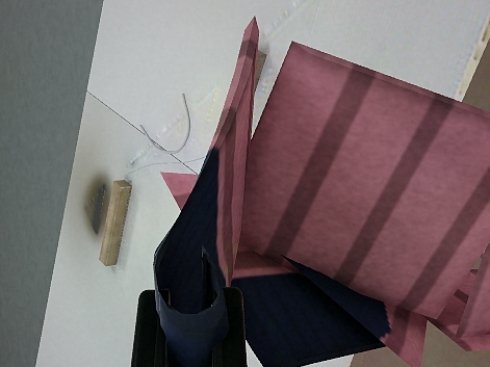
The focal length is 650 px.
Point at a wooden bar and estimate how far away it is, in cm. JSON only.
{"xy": [113, 215], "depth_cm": 128.6}
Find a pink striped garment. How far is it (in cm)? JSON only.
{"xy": [314, 210], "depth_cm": 21.3}
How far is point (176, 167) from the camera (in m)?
1.165
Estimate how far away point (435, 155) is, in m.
0.200
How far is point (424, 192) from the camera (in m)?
0.206
